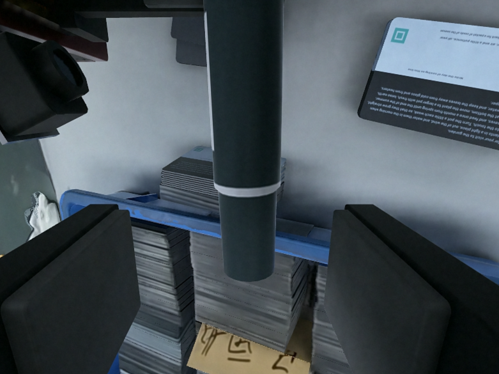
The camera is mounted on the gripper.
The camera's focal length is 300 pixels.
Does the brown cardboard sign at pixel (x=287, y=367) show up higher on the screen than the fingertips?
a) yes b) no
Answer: b) no
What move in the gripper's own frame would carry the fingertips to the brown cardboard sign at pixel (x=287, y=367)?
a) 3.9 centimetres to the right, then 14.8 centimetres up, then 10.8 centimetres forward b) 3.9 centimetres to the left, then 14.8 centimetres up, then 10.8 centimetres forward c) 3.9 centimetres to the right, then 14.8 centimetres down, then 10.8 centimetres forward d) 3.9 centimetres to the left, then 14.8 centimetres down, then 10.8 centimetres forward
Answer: c) 3.9 centimetres to the right, then 14.8 centimetres down, then 10.8 centimetres forward
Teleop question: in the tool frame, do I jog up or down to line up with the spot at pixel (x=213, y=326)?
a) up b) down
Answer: b) down
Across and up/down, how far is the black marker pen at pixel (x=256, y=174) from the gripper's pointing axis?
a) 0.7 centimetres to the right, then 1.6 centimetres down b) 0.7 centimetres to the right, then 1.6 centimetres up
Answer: b) 0.7 centimetres to the right, then 1.6 centimetres up
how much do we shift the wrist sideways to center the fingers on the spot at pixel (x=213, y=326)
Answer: 1.9 centimetres to the left.
